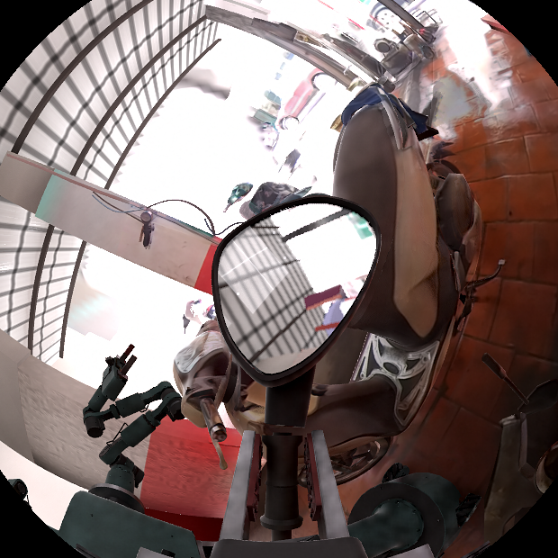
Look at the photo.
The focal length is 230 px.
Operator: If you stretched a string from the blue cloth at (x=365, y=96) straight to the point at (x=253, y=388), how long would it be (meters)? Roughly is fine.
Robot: 1.02 meters
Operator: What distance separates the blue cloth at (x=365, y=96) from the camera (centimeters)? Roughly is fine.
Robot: 62 centimeters
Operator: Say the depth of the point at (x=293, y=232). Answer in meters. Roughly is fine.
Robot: 0.15 meters
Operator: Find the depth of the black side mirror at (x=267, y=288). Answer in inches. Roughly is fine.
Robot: 5 inches
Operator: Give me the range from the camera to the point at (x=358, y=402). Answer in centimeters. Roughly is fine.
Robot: 73 centimeters
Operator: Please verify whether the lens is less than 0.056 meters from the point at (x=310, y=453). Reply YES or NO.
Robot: NO
